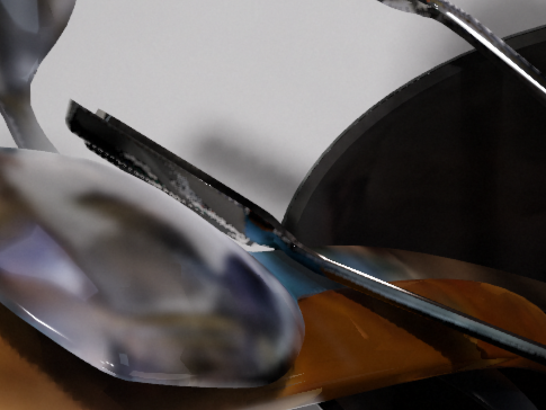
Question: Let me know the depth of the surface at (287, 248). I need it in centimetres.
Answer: 31.8 cm

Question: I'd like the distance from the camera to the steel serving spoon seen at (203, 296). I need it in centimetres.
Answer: 25.3 cm

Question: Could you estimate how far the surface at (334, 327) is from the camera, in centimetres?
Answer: 31.5 cm

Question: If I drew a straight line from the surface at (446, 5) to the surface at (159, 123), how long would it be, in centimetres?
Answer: 19.4 cm

